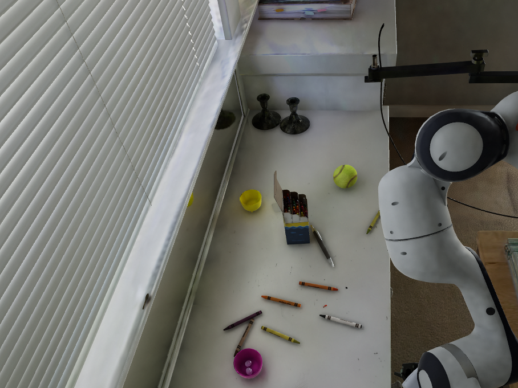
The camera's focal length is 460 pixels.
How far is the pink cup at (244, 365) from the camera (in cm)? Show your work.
Actual span ≈ 5.9 cm
Opposite edges: (237, 373), (258, 352)
Span in pixels = √((258 − 237)² + (373 − 352)²) = 30 px
Distance = focal length × actual span / span in pixels = 460 × 5.9 / 30 = 90.5 cm
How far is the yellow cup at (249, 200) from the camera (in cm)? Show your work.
Actual span ≈ 5.9 cm
Opposite edges: (242, 205), (261, 194)
Span in pixels = √((261 − 242)² + (205 − 194)²) = 22 px
Distance = focal length × actual span / span in pixels = 460 × 5.9 / 22 = 123.4 cm
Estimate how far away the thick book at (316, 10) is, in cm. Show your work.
Actual span ≈ 29.4 cm
Opposite edges: (258, 10), (354, 10)
Span in pixels = 354 − 258 = 96 px
Distance = focal length × actual span / span in pixels = 460 × 29.4 / 96 = 140.9 cm
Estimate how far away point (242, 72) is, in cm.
137.1
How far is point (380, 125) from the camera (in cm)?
137.5
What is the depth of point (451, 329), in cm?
183.8
